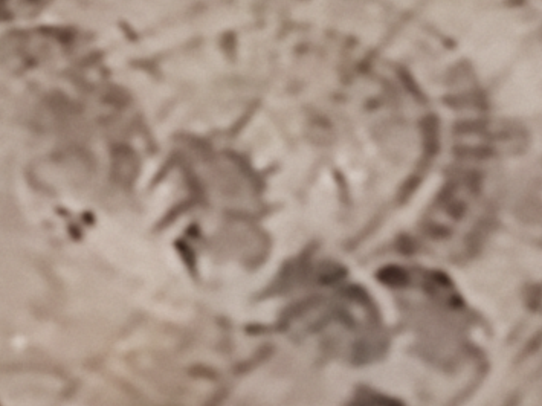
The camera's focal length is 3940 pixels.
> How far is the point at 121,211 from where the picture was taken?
58.6 centimeters.
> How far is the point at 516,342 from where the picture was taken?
57.2 centimeters.
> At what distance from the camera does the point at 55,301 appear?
57.7 centimeters.
